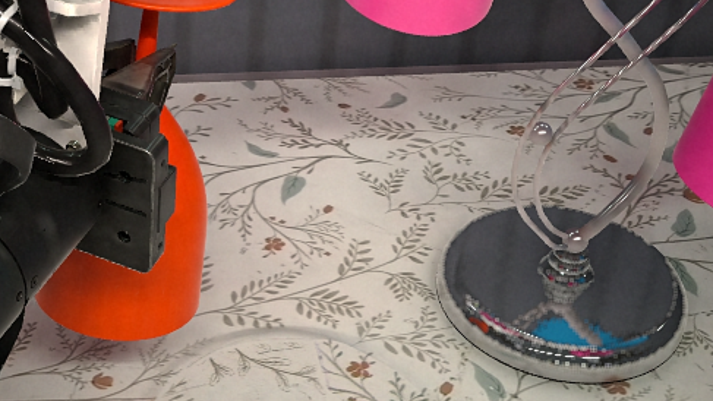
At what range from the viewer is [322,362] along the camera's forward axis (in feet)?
2.149

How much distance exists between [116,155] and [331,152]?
14.80 inches

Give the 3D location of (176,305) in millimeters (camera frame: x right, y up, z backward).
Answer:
(-86, -50, -571)

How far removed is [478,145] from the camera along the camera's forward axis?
2.760ft

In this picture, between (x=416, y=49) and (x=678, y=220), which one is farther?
(x=416, y=49)

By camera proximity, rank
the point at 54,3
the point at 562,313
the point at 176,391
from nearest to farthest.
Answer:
the point at 54,3 → the point at 176,391 → the point at 562,313

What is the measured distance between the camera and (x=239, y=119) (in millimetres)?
840

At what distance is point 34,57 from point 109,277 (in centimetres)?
16.9

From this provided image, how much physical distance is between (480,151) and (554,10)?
186 mm

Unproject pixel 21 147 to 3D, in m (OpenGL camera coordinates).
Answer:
(-0.104, 0.017, -0.370)

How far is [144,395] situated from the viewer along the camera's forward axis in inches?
24.48

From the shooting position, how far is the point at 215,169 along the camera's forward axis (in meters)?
0.789

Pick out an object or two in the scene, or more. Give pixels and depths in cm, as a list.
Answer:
- metal wine glass rack (530, 297): 68.2 cm

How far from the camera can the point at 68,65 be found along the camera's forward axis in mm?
406

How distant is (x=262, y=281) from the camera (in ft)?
2.308

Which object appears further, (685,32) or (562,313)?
(685,32)

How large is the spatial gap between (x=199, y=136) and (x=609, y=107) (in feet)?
1.002

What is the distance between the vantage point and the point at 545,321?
0.667 m
